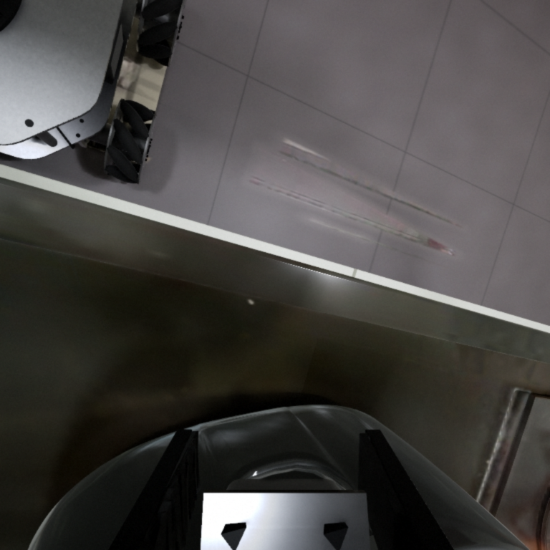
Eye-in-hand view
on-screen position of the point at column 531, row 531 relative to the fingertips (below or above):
Below
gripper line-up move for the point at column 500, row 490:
9.1 inches right; 6.2 inches down
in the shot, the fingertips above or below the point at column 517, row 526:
Above
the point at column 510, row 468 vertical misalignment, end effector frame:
5.3 inches down
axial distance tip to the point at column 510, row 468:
7.4 inches
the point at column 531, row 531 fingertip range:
16.3 inches
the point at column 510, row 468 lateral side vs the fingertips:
Right
